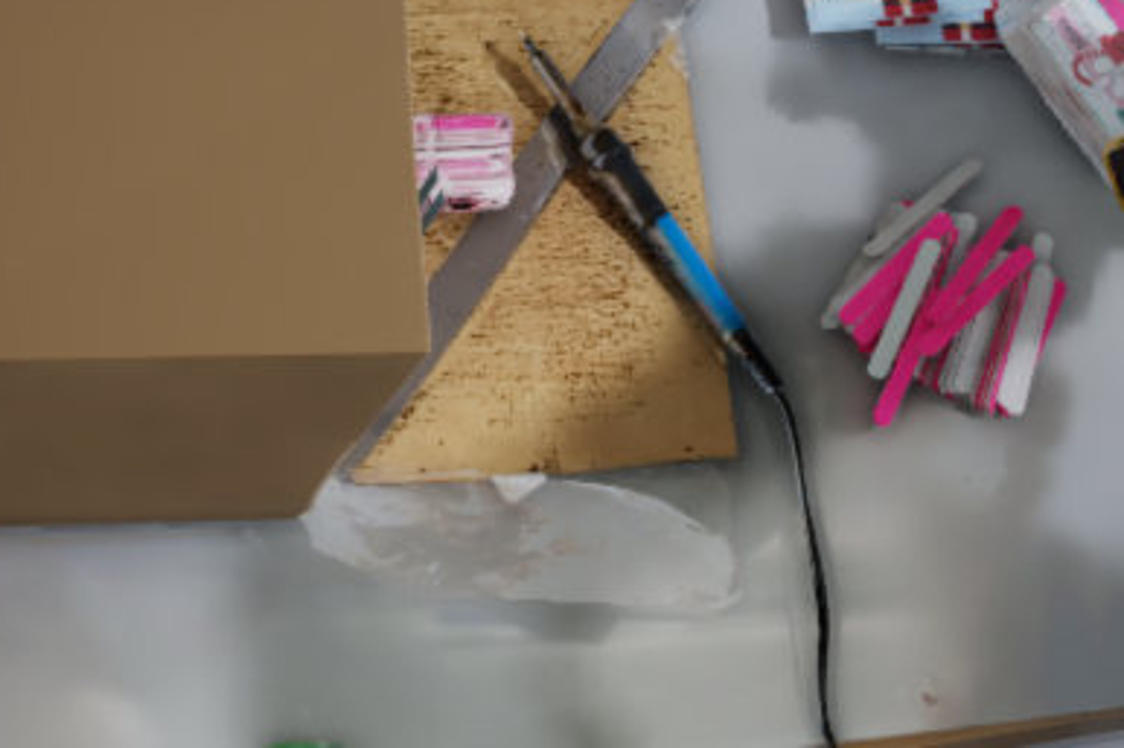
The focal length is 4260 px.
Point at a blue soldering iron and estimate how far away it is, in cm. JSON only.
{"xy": [598, 155], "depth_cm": 208.0}
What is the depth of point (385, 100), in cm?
178.9
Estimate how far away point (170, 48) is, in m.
1.79
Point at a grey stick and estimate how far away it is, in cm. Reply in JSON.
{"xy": [942, 187], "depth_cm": 210.7}
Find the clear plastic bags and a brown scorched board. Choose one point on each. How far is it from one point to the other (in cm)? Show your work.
Clear plastic bags: at (522, 522), depth ≈ 200.4 cm
Brown scorched board: at (578, 362), depth ≈ 205.6 cm
Offset across the image ≈ 8.0 cm
Depth offset = 205.6 − 200.4 = 5.2 cm
Total distance = √(offset across the image² + depth offset²) = √(8.0² + 5.2²) = 9.5 cm
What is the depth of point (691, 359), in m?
2.06
